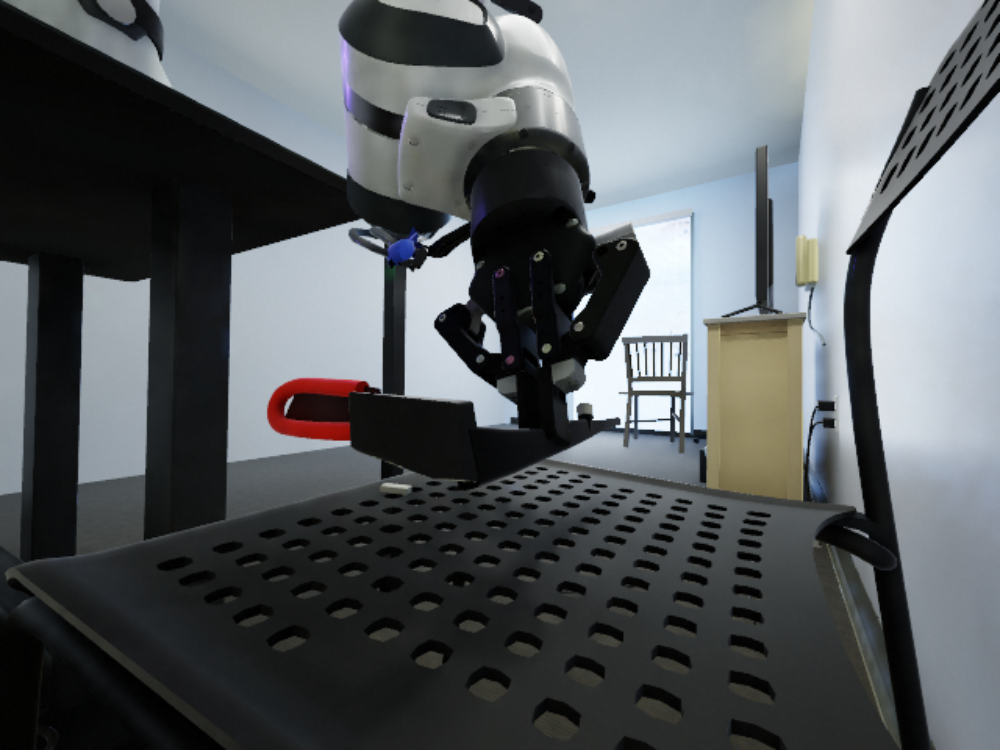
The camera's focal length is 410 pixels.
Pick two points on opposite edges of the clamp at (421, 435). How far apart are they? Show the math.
True size ≈ 13.6 cm
Edge pixels: (268, 420), (563, 450)
Size in the image = sqrt((563 - 268)^2 + (450 - 420)^2) = 297 px
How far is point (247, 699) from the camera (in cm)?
11.1
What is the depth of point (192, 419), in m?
0.485
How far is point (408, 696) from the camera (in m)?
0.118
